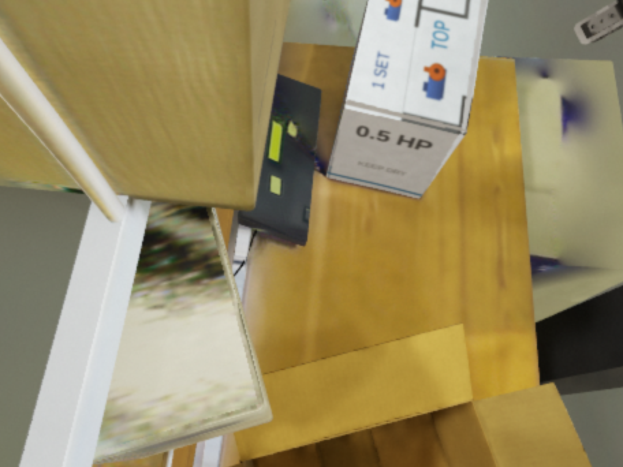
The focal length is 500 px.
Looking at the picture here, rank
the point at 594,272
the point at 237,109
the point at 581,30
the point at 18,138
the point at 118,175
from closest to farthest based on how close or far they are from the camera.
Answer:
the point at 237,109 < the point at 18,138 < the point at 118,175 < the point at 581,30 < the point at 594,272

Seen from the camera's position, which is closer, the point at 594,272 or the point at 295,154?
the point at 295,154

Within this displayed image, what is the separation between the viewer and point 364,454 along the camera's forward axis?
0.836 m

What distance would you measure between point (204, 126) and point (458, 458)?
0.742 metres

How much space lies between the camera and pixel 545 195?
1.218 meters

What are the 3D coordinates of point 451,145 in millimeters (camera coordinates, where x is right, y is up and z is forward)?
(218, 141, 824)

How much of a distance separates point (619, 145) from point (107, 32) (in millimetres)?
1392

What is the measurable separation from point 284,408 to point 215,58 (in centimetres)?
53.8

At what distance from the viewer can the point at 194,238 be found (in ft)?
1.037

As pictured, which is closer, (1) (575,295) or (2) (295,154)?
(2) (295,154)

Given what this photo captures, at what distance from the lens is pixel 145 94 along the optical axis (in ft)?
0.599

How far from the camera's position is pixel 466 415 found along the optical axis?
0.709 metres

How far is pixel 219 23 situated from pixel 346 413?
0.578 meters

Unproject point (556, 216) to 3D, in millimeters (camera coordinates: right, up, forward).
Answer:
(548, 40, 1198)

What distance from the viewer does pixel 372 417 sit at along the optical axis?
65.1cm

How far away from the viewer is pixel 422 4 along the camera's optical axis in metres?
0.872

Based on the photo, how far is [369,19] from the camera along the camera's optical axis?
2.793 feet
